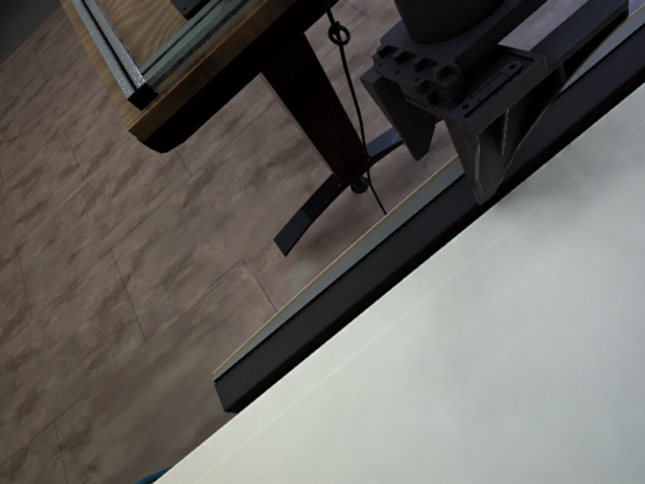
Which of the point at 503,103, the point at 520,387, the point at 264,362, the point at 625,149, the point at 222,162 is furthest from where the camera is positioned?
the point at 222,162

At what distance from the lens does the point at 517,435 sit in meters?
0.23

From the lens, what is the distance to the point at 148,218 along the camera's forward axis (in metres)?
1.64

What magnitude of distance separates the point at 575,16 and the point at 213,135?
5.241ft

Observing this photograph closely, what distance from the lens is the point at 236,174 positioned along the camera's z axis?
1541 millimetres

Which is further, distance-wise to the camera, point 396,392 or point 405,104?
point 405,104

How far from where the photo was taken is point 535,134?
330 mm

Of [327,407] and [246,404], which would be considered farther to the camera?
[246,404]

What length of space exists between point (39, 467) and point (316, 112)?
1.56m

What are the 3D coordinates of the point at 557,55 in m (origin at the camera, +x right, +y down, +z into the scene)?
(0.117, -0.092, 0.204)

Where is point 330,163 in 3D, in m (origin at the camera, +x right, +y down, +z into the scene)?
(0.019, -0.197, 1.023)

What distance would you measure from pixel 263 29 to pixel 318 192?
0.54 m

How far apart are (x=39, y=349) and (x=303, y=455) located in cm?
179.5

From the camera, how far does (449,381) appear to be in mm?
249

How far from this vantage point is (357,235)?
126.2 centimetres

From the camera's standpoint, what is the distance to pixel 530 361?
9.32 inches

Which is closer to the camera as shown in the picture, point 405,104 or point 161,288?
point 405,104

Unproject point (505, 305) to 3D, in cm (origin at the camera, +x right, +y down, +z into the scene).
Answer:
(11.3, 3.9, 25.2)

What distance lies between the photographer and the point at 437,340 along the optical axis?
259mm

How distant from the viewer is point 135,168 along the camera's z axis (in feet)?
5.85

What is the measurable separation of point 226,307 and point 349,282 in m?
1.08

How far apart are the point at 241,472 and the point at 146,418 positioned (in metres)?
1.24

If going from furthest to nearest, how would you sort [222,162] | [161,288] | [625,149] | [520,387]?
[222,162] → [161,288] → [625,149] → [520,387]
